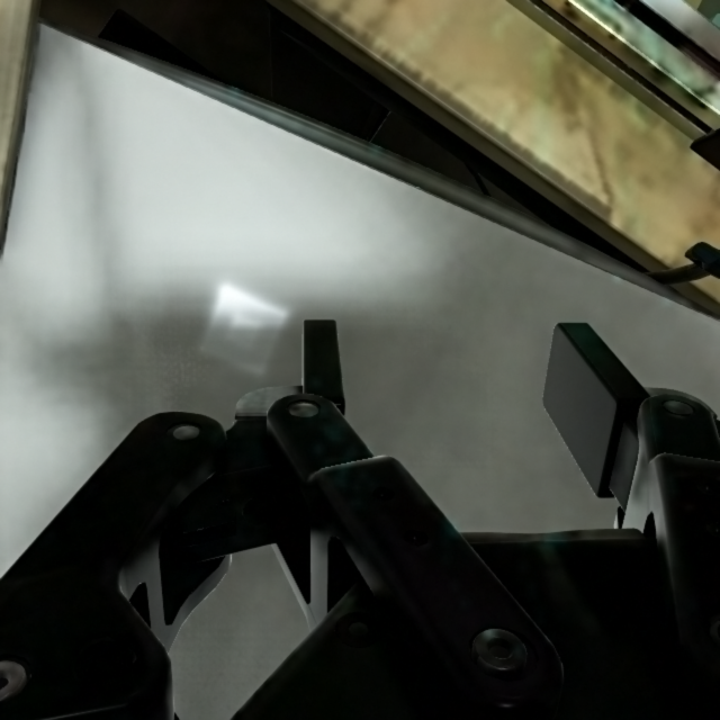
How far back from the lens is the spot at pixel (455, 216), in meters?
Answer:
0.226 m, roughly.
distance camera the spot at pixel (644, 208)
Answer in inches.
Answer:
Depth: 17.2 in.
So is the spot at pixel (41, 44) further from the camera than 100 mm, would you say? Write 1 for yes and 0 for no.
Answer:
1
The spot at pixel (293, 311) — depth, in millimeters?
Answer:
Looks like 222 mm.
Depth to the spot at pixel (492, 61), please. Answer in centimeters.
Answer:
About 42.4 cm from the camera.
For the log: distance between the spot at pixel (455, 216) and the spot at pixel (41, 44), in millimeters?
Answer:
That's roughly 125 mm.
